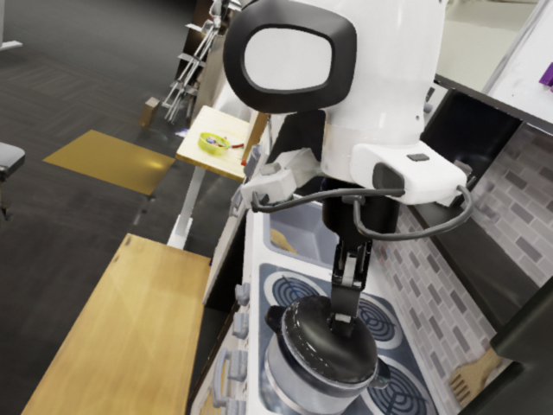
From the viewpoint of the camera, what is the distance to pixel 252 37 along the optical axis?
287mm

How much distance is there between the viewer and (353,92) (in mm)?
299

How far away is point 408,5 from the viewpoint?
26.8cm

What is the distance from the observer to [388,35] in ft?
0.90

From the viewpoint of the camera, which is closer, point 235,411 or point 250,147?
point 235,411

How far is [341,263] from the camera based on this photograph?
0.36m

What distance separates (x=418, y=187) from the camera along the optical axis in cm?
27.0

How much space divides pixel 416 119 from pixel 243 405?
1.204 feet

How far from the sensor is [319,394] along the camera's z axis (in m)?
0.39

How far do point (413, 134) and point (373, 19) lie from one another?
0.10 meters

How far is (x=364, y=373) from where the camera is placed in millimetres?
395

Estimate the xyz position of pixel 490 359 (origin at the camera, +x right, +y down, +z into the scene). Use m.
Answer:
(0.261, 0.185, 0.452)

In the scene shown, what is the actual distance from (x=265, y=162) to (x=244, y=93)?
567 mm

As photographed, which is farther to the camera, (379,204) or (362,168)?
(379,204)

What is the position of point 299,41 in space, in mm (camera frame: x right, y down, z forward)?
(17, -124, 278)

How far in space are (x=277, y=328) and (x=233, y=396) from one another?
169 millimetres

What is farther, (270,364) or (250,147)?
(250,147)
